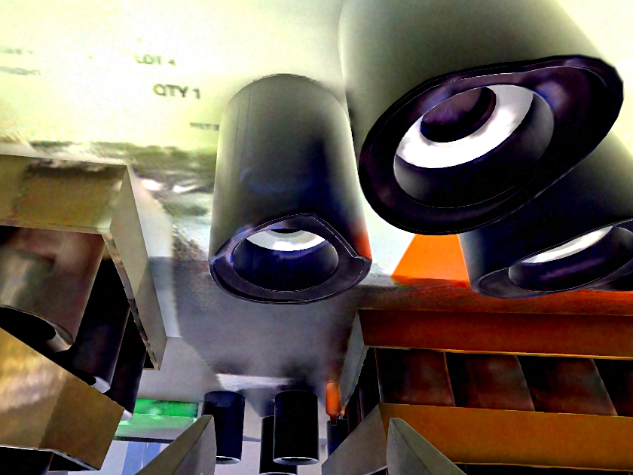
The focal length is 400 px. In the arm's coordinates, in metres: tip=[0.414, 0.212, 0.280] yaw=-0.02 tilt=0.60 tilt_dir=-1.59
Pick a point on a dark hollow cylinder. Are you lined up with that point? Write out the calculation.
Dark hollow cylinder: pixel (301, 170)
Going straight down, the gripper lands at: (297, 36)
Offset right in the image ≈ 0.001 m
Offset up in the image ≈ -0.024 m
Image right, in the arm's axes = (cos(yaw), sin(yaw)) = (cos(-0.02), sin(-0.02)) = (1.000, -0.020)
Image up, in the arm's axes = (-sin(yaw), cos(yaw)) = (0.020, 1.000)
Move = offset right · image right + offset up · image up = 0.001 · (1.000, -0.020) + (-0.024) · (0.020, 1.000) = (0.001, -0.024) m
New position = tip + move = (0.414, 0.212) + (0.001, -0.024) = (0.415, 0.188) m
Distance to move = √(0.001² + (-0.024)²) = 0.024 m
Lined up (within 0.02 m)? 0.024 ≥ 0.02, so no
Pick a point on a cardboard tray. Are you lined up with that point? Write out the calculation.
Cardboard tray: pixel (99, 197)
Going straight down, the gripper lands at: (297, 36)
Offset right in the image ≈ -0.143 m
Offset up in the image ≈ -0.089 m
Image right, in the arm's axes = (cos(yaw), sin(yaw)) = (cos(-0.02), sin(-0.02)) = (1.000, -0.020)
Image up, in the arm's axes = (-sin(yaw), cos(yaw)) = (0.020, 1.000)
Move = offset right · image right + offset up · image up = -0.143 · (1.000, -0.020) + (-0.089) · (0.020, 1.000) = (-0.145, -0.086) m
New position = tip + move = (0.414, 0.212) + (-0.145, -0.086) = (0.269, 0.126) m
Distance to move = √((-0.145)² + (-0.086)²) = 0.169 m
Lined up (within 0.02 m)? 0.169 ≥ 0.02, so no
